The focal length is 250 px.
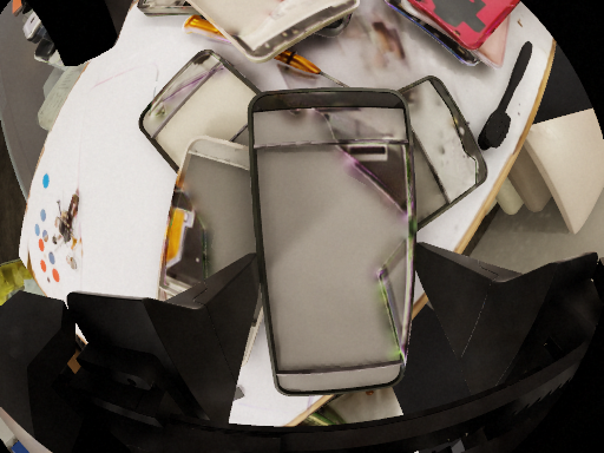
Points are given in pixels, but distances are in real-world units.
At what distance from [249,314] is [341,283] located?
45mm

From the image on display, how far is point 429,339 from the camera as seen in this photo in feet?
1.061

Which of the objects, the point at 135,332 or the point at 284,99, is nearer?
the point at 135,332

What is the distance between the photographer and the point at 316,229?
111 mm

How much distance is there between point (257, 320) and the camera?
0.443 feet

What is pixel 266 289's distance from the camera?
112mm

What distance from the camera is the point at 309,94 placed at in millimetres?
99

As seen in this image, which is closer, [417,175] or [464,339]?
[464,339]

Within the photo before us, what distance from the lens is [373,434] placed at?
26 mm

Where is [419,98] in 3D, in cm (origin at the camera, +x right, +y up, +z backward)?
(6.9, 7.5, -12.6)

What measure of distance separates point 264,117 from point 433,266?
0.308 ft

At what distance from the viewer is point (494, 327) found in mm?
57

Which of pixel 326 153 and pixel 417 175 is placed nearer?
pixel 326 153

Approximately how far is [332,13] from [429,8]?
0.069 m

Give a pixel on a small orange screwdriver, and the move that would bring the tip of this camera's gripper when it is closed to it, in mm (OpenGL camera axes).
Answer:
[296,63], offset (-18, 108, -11)

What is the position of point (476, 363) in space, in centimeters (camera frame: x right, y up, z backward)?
(5.9, -4.6, -6.3)

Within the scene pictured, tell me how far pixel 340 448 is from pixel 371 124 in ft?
0.362

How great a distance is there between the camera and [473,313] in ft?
0.220

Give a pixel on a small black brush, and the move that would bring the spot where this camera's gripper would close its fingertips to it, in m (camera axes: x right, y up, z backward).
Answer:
[499,119], offset (0.109, 0.082, -0.003)
